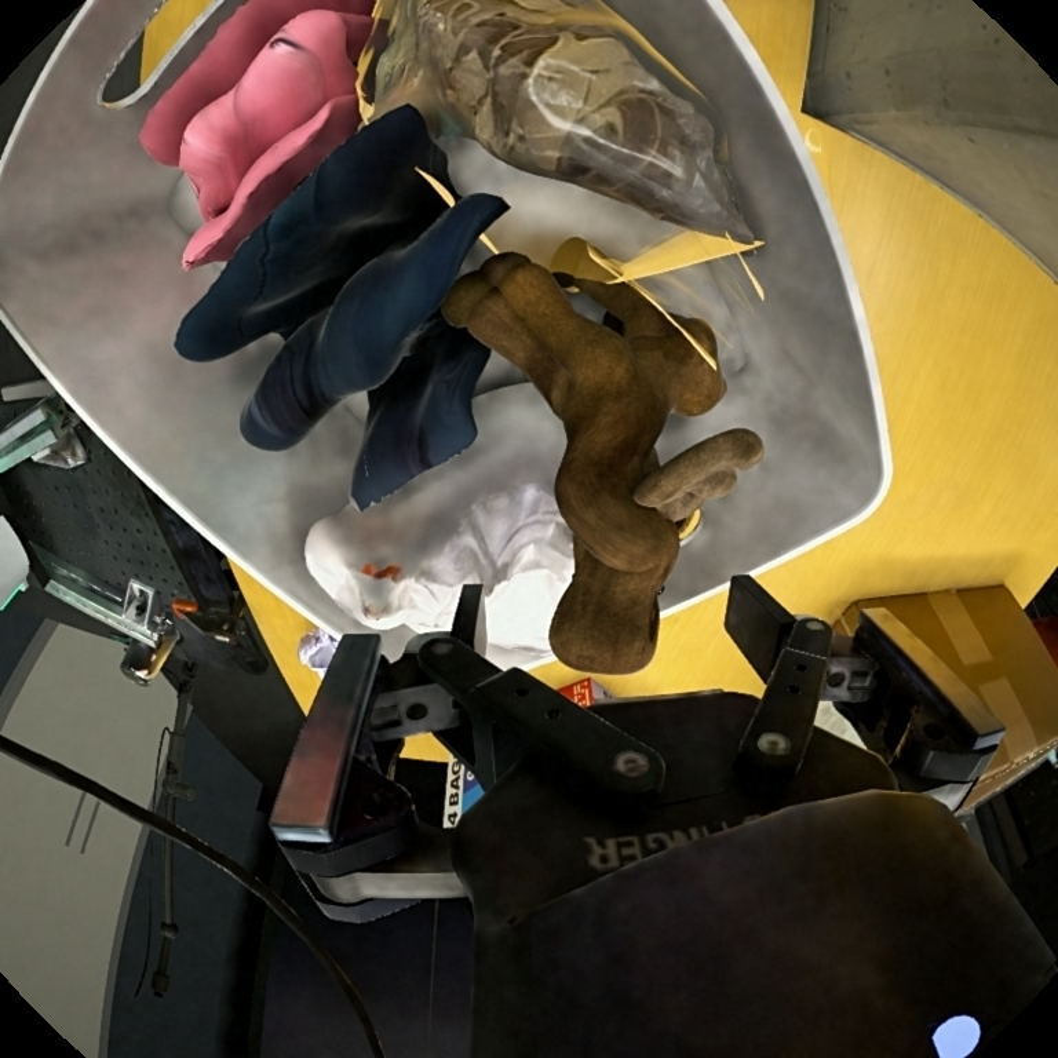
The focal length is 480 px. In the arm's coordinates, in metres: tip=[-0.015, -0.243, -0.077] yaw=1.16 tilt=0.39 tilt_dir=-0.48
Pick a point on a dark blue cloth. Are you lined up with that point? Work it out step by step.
Dark blue cloth: pixel (342, 313)
Where the gripper would land: (602, 568)
Offset right in the image ≈ -0.102 m
Offset up in the image ≈ 0.086 m
Image right, in the arm's axes = (cos(yaw), sin(yaw)) = (cos(1.16), sin(1.16)) = (0.399, 0.917)
Image up, in the arm's axes = (-sin(yaw), cos(yaw)) = (-0.917, 0.399)
Move = offset right × image right + offset up × image up = -0.102 × (0.399, 0.917) + 0.086 × (-0.917, 0.399) = (-0.120, -0.059) m
New position = tip + move = (-0.015, -0.243) + (-0.120, -0.059) = (-0.135, -0.302) m
Length of the move = √((-0.120)² + (-0.059)²) = 0.134 m
Lined up (within 0.02 m)? 0.134 ≥ 0.02, so no
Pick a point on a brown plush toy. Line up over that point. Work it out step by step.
Brown plush toy: pixel (579, 360)
Where the gripper would land: (602, 568)
Offset right in the image ≈ -0.007 m
Offset up in the image ≈ 0.058 m
Image right, in the arm's axes = (cos(yaw), sin(yaw)) = (cos(1.16), sin(1.16)) = (0.399, 0.917)
Image up, in the arm's axes = (-sin(yaw), cos(yaw)) = (-0.917, 0.399)
Move = offset right × image right + offset up × image up = -0.007 × (0.399, 0.917) + 0.058 × (-0.917, 0.399) = (-0.056, 0.017) m
New position = tip + move = (-0.015, -0.243) + (-0.056, 0.017) = (-0.071, -0.226) m
Length of the move = √((-0.056)² + 0.017²) = 0.059 m
Lined up before the move (within 0.02 m)? 0.059 ≥ 0.02, so no
